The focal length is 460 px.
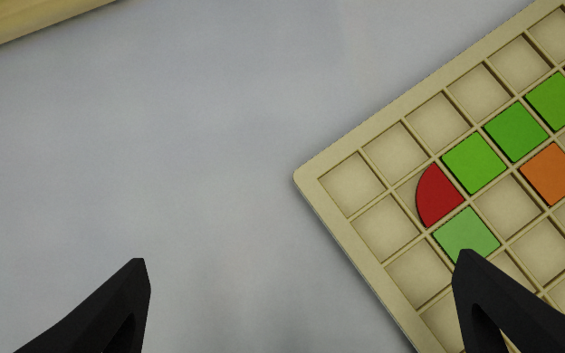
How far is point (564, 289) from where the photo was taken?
234 millimetres

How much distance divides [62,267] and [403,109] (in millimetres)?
201

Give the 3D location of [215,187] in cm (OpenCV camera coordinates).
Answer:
(-3.6, 0.6, 25.2)

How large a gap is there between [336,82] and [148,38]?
11.3cm

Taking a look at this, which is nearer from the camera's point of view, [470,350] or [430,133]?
[470,350]

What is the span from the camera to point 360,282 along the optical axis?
0.790 ft

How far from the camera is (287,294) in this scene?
0.789 ft

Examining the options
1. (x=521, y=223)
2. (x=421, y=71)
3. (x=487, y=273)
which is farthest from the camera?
(x=421, y=71)

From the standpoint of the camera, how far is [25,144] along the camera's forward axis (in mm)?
259

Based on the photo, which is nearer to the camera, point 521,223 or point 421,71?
point 521,223

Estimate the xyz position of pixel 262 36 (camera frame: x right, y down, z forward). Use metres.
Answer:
(-0.012, -0.082, 0.270)

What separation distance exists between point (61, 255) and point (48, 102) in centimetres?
8.7

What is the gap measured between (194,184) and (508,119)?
6.83 inches

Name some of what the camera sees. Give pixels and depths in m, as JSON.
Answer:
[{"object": "orange tile", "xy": [546, 174], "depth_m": 0.242}, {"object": "red quarter circle tile", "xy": [444, 194], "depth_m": 0.241}, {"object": "green tile", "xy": [468, 164], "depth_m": 0.244}]

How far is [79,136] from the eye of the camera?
260mm

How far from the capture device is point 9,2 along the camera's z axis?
25.3 cm

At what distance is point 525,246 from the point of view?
0.238 metres

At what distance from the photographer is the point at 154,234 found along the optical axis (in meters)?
0.248
